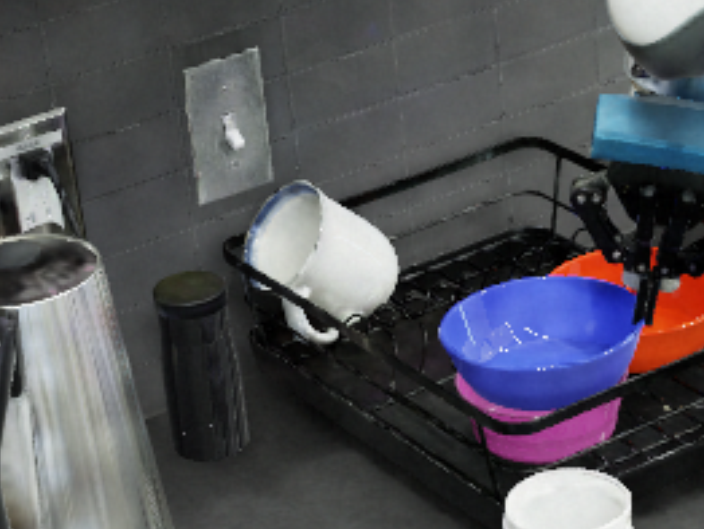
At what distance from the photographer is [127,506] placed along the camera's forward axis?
1703mm

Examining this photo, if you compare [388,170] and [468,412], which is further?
[388,170]

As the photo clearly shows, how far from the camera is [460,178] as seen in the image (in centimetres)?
206.7

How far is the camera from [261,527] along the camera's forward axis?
180.6 centimetres

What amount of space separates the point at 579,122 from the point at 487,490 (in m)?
0.483

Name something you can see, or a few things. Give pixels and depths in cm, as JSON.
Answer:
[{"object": "black cylindrical container", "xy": [202, 345], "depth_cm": 185.5}, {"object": "black dish rack", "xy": [382, 353], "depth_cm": 176.0}]

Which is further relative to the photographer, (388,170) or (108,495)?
(388,170)

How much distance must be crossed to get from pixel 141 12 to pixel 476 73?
31.8cm

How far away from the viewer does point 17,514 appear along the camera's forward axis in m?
1.665

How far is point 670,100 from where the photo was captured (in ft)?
5.252

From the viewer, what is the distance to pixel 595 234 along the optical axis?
1.689m

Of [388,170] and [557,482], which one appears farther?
[388,170]

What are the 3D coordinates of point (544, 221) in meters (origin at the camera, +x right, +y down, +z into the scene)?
(0.161, -0.036, 2.131)

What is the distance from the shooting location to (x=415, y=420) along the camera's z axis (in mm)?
1877

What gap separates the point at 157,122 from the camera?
1890mm

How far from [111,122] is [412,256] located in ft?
1.033

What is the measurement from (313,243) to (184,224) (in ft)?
0.371

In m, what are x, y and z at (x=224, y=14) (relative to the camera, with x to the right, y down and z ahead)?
(-0.095, -0.185, 1.892)
